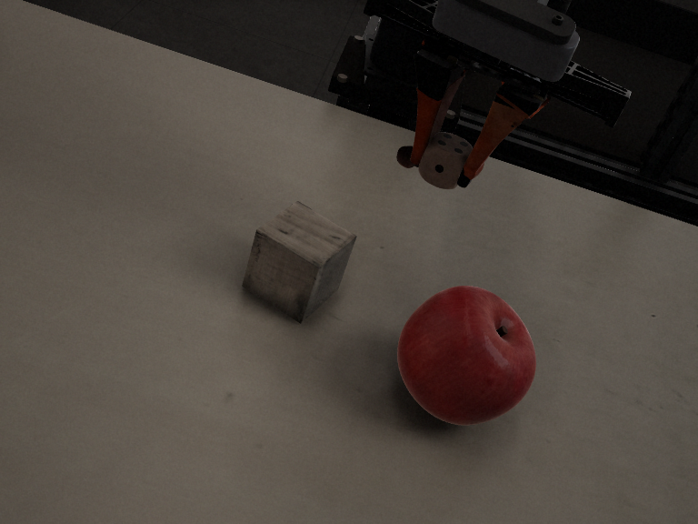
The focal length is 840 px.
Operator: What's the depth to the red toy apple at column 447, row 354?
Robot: about 18.1 in
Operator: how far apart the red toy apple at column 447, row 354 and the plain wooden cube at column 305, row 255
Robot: about 4.4 in
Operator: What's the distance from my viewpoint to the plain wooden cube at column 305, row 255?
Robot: about 20.2 in
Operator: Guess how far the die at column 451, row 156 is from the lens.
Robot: about 20.3 in
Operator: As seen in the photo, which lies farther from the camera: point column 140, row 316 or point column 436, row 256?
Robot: point column 436, row 256
